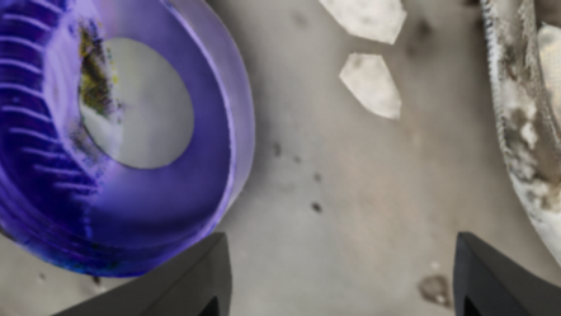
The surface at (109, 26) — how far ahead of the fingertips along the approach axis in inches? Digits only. 4.2
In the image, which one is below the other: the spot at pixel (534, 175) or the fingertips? the fingertips
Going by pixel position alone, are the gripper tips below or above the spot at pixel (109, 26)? below
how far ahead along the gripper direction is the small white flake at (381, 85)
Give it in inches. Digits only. 3.3
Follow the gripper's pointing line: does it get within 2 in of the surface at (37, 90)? nope
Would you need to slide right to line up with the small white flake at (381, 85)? yep
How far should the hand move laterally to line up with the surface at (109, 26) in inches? left by 3.1
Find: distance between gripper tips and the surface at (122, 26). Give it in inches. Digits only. 5.1
